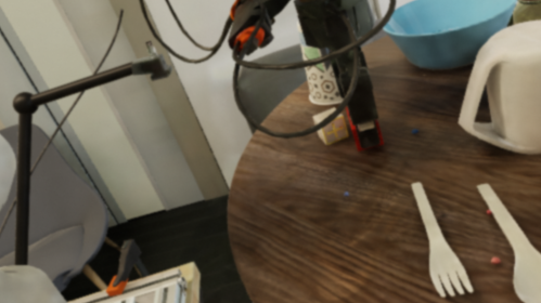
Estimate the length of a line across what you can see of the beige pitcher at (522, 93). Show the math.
Real span ≈ 12.1 cm
Opposite edges: (522, 22), (522, 153)
Span in pixels = 153 - 22 = 131 px
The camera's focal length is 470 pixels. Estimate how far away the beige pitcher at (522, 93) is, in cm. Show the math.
Depth = focal length * real span / span in pixels = 470 * 12.1 / 131 = 43.4 cm
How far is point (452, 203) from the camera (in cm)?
41.0
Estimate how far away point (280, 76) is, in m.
1.810
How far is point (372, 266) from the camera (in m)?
0.378
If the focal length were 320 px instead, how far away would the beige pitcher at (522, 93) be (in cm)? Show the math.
Depth = focal length * real span / span in pixels = 320 * 12.1 / 131 = 29.6 cm
